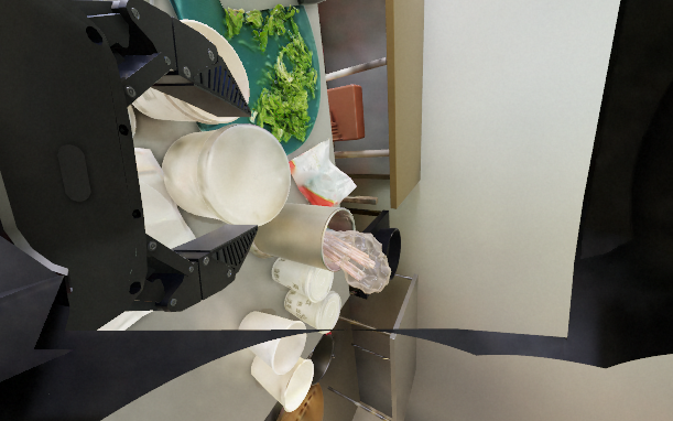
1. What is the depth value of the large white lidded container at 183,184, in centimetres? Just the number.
25.1
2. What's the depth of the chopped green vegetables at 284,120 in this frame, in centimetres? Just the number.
41.4
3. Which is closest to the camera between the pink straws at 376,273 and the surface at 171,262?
surface at 171,262
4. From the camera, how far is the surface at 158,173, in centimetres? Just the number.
26.5
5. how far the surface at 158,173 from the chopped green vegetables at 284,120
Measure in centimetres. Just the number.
22.2
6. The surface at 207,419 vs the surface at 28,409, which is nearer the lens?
surface at 28,409
